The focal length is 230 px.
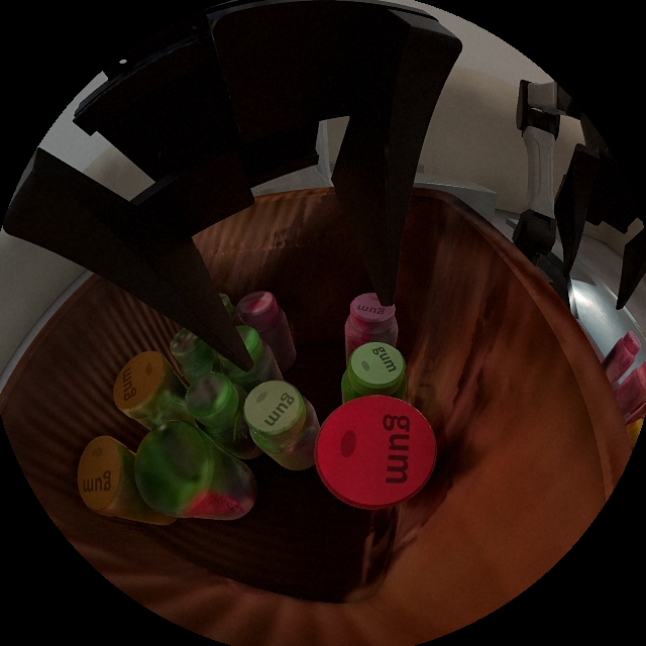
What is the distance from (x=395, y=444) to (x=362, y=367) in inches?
2.08

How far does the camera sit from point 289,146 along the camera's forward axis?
3.66 inches

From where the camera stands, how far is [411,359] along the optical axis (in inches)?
9.04

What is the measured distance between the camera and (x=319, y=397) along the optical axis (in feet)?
0.734

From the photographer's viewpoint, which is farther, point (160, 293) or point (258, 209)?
point (258, 209)

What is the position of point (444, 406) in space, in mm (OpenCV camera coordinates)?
(74, 51, 121)

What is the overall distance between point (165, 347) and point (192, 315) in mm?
210

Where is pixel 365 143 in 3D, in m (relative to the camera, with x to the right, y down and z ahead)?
(0.015, -0.062, 0.062)

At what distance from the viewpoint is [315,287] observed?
23.4 centimetres

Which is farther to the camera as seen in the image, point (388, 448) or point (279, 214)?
point (279, 214)

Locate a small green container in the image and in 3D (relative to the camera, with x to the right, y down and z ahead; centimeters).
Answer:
(295, 450), at (-1.7, 8.0, 13.0)

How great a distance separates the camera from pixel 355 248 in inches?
8.09

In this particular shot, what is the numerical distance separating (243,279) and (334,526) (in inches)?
9.90

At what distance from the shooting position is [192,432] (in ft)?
0.379

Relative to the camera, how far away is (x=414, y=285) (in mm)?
213

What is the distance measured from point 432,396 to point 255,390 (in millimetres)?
120

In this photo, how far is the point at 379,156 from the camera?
0.060m

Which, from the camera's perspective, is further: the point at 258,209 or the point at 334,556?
the point at 258,209
